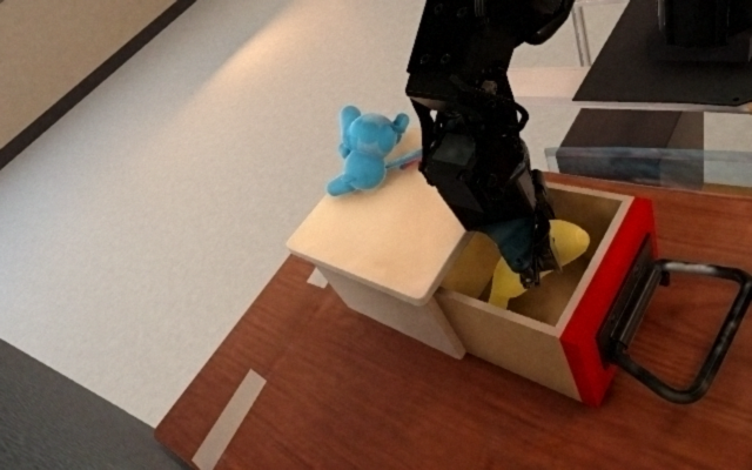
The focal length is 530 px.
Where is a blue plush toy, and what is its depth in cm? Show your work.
Location: (370, 172)
Opposite edges: (371, 189), (382, 115)
Apparent size = sqrt((382 - 371)^2 + (189 - 115)^2) = 75 px
True size ≈ 5.9 cm
Distance = focal length * true size / apparent size = 530 * 5.9 / 75 = 41.7 cm
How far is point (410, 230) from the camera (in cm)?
38.8
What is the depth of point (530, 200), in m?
0.31
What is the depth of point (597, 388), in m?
0.34
